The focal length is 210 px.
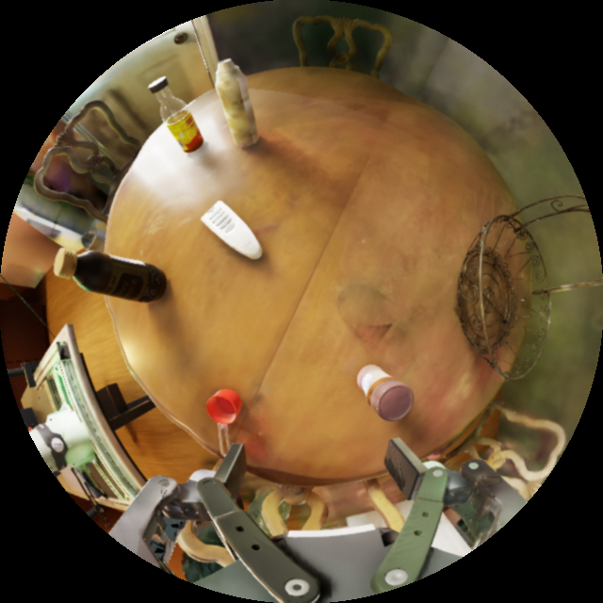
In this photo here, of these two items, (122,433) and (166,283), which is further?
(122,433)

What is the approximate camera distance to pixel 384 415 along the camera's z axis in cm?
19.9

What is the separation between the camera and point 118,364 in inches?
40.83

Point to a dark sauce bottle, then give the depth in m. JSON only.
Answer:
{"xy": [105, 282], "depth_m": 0.181}

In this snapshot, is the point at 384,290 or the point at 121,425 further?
the point at 121,425

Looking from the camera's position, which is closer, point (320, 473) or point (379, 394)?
point (379, 394)

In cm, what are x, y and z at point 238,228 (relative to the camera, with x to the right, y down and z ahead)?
(-9.9, -11.6, 30.7)

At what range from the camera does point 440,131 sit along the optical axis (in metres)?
0.37

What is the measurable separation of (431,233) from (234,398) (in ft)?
1.52

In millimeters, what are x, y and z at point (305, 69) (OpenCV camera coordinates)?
(14, -780, 383)

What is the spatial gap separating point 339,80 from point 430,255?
61.7cm

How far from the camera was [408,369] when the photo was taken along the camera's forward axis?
31.9 centimetres

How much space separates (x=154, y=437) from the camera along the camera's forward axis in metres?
1.00

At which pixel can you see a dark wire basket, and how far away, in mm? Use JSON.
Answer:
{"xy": [497, 369], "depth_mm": 208}

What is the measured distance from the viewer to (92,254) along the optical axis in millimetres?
160

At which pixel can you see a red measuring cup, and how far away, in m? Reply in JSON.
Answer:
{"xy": [227, 413], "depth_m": 0.306}

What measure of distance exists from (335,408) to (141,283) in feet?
1.21

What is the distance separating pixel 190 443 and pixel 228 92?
5.319 feet

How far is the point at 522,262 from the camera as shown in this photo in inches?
13.46

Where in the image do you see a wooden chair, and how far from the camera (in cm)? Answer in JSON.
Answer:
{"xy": [90, 209], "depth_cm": 51.3}

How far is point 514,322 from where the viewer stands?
329mm
